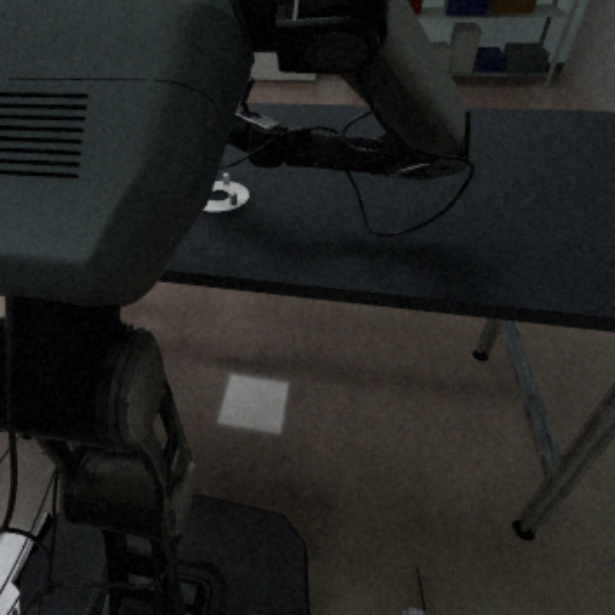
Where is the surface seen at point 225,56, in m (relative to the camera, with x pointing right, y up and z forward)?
(-0.078, 0.227, 0.405)

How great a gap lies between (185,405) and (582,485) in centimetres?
124.5

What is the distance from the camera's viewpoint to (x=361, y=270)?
2.853ft

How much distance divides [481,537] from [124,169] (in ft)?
4.814

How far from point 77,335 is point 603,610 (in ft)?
4.949

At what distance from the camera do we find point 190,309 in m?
2.054

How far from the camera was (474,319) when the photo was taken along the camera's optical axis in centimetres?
215.1

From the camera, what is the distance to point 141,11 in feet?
1.204

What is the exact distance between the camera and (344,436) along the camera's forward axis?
65.82 inches

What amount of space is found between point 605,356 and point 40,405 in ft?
6.888

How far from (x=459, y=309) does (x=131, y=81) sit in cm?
63.2

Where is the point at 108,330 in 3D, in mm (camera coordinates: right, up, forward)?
(-203, -20, 448)

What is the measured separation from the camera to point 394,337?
2.036 metres

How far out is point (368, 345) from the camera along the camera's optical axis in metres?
1.987

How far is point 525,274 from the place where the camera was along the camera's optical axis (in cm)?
89.3

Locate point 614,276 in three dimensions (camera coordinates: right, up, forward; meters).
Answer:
(0.482, 0.063, 0.905)

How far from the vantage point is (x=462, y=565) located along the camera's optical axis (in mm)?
1426
